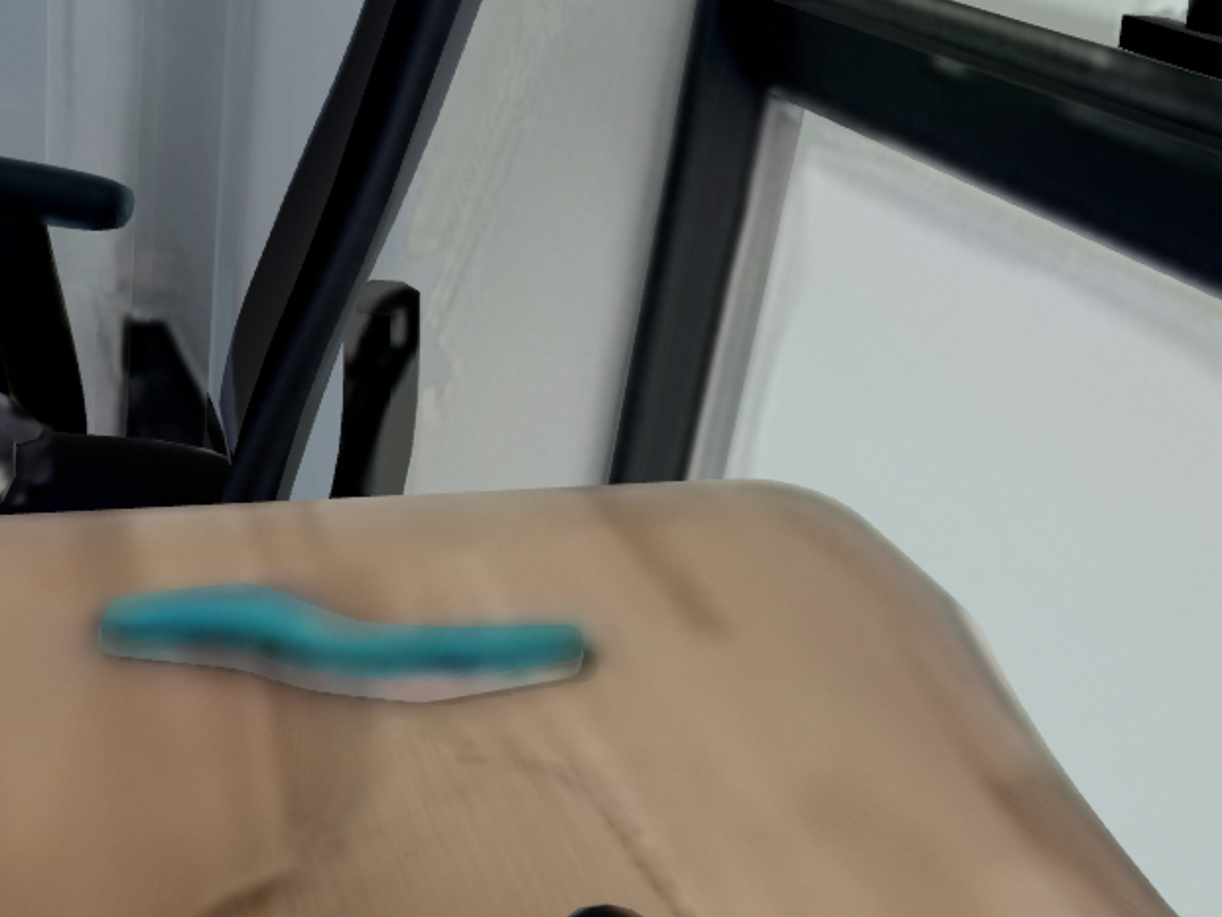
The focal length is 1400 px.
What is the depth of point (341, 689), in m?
0.49
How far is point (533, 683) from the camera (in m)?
0.52
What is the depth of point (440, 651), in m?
0.51
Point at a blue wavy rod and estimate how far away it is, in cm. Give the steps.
Location: (477, 663)
Edges: (104, 614), (573, 675)
Span in pixels = √((573 − 104)² + (675 − 614)²) = 473 px
Real span ≈ 17.1 cm
Depth = focal length × real span / span in pixels = 1400 × 17.1 / 473 = 50.6 cm
